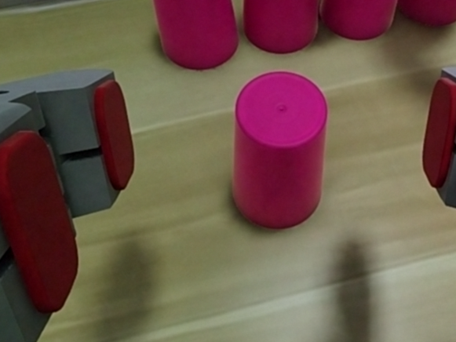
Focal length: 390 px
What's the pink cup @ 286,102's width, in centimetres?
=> 4.6 centimetres
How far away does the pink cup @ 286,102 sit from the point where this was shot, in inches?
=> 7.3 inches
